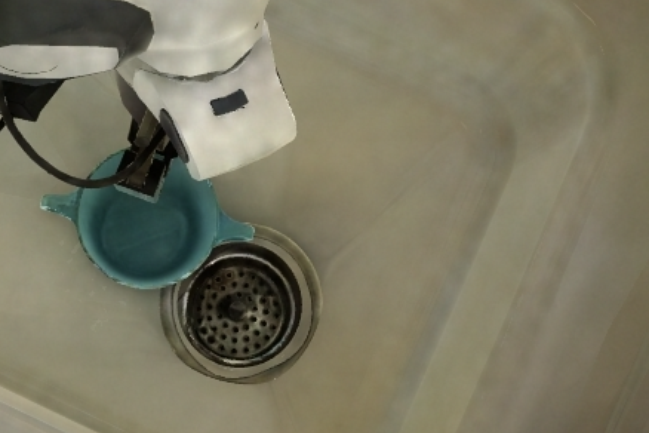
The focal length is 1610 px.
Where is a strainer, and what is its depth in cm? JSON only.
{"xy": [220, 303], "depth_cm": 119.6}
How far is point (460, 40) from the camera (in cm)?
109.8
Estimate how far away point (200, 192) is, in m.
1.127
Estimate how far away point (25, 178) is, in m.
1.159
